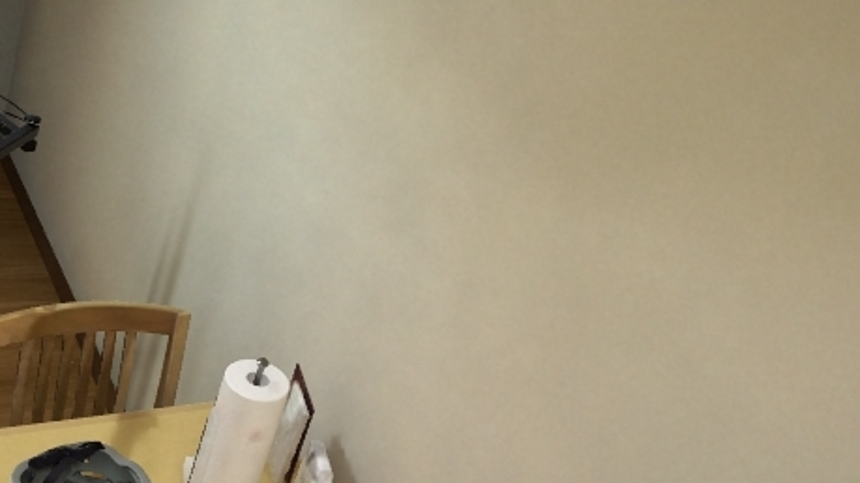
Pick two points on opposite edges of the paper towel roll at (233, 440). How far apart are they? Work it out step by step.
True size ~ 12.3 cm
Edges: (204, 431), (269, 452)
Size in pixels = sqrt((269 - 204)**2 + (452 - 431)**2) = 68 px
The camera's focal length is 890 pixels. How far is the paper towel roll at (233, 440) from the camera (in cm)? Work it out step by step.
Distance from the camera = focal length * true size / size in pixels = 890 * 12.3 / 68 = 161.0 cm
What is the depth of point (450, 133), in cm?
164.7
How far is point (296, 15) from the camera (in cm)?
213.6
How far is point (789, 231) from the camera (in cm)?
110.9
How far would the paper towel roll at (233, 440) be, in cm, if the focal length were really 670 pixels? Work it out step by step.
Distance from the camera = focal length * true size / size in pixels = 670 * 12.3 / 68 = 121.2 cm
